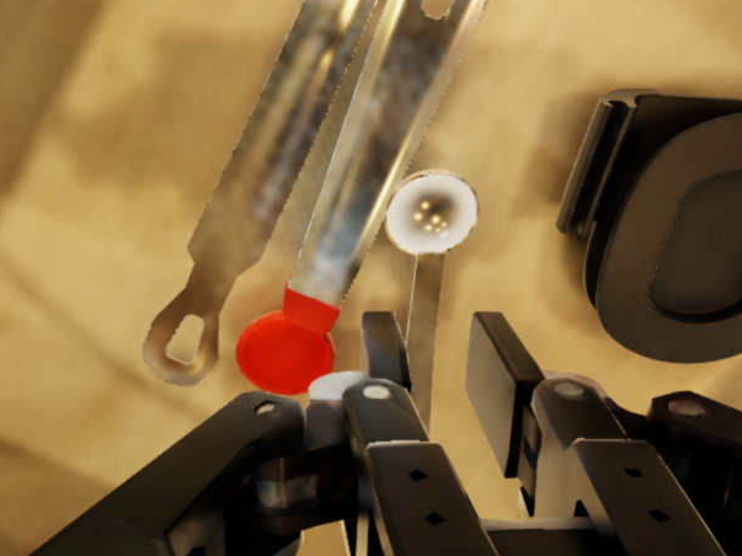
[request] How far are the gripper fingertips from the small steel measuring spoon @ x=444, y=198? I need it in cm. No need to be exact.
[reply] The gap between the jaw tips and the small steel measuring spoon @ x=444, y=198 is about 3 cm.
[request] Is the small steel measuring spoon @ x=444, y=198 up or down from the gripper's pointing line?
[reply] For pointing at the small steel measuring spoon @ x=444, y=198, the required vertical shift in gripper coordinates is up.
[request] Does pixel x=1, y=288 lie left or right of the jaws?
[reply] From the hand's current position, pixel x=1, y=288 is to the left.
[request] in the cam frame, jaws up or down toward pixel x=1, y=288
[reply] Judging by the wrist camera, the tool tip reaches alignment with pixel x=1, y=288 by moving up.
